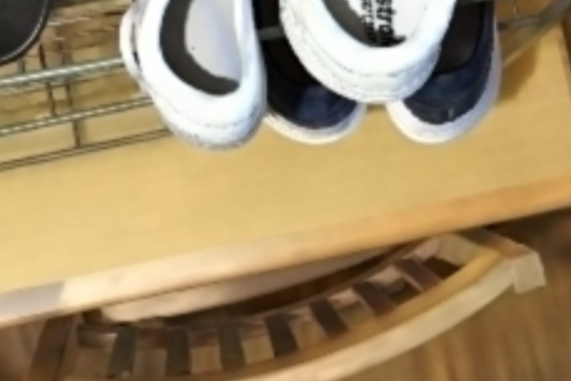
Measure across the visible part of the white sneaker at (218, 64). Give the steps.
True span ≈ 7.1 cm
Endpoints: (142, 76), (264, 58)
Span in pixels = √((264 - 142)² + (76 - 58)²) = 123 px
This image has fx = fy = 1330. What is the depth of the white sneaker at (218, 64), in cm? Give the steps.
Distance = focal length × true span / span in pixels = 1330 × 7.1 / 123 = 76.8 cm
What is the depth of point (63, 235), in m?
1.226
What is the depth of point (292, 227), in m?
1.267
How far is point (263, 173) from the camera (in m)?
1.271
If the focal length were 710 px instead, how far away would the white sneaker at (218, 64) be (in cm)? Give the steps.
Distance = focal length × true span / span in pixels = 710 × 7.1 / 123 = 41.0 cm
